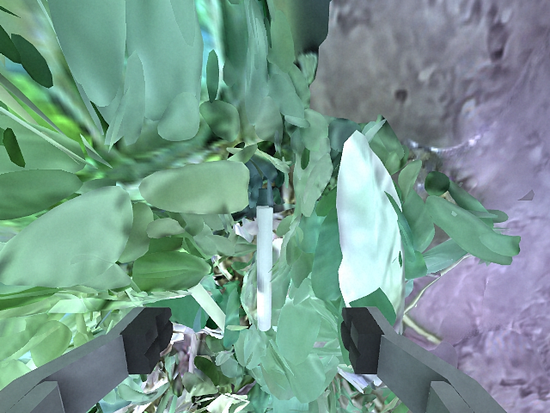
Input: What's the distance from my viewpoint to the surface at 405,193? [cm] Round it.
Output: It's 19 centimetres away.
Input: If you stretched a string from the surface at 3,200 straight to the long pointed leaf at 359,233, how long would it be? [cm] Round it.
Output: About 20 centimetres apart.
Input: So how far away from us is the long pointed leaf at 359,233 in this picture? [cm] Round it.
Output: The depth is 16 centimetres.
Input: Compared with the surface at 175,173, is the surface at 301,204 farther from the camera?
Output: Yep.
